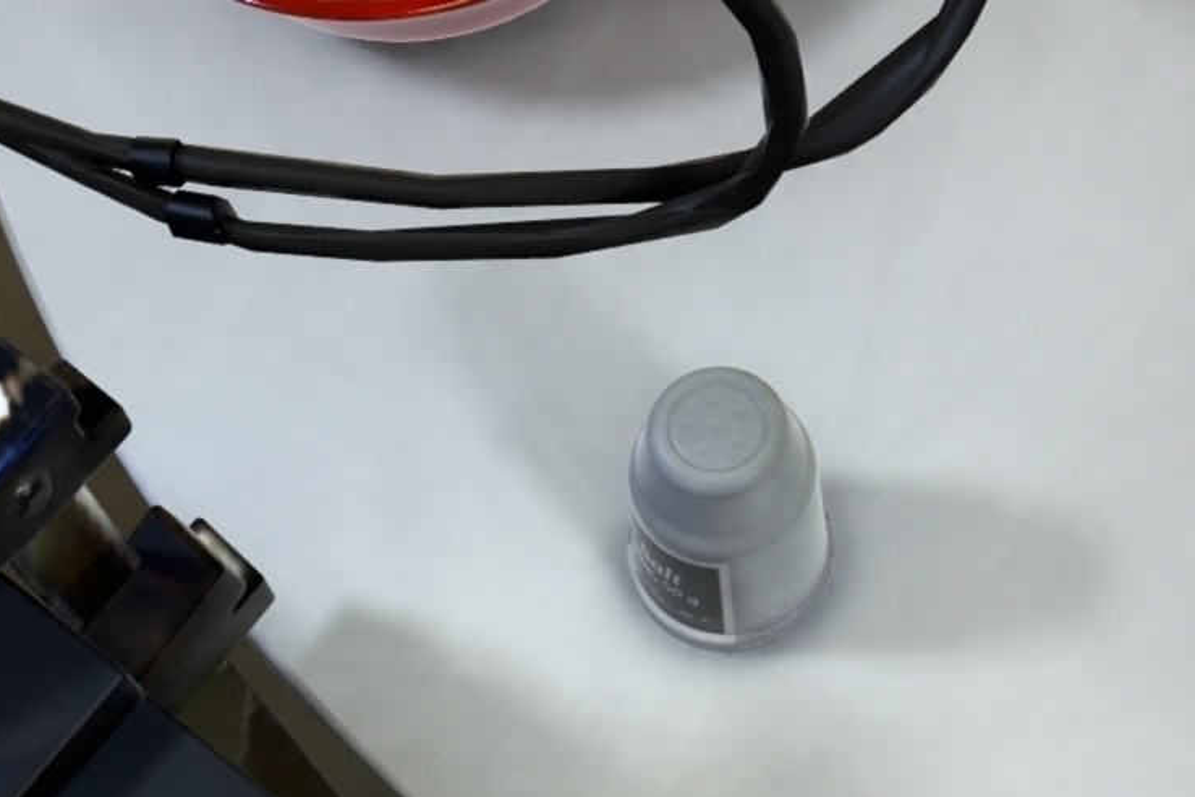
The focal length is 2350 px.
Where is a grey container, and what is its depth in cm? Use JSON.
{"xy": [750, 494], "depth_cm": 45.9}
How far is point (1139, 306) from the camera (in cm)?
53.3
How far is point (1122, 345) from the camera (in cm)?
53.1
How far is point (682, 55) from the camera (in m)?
0.574
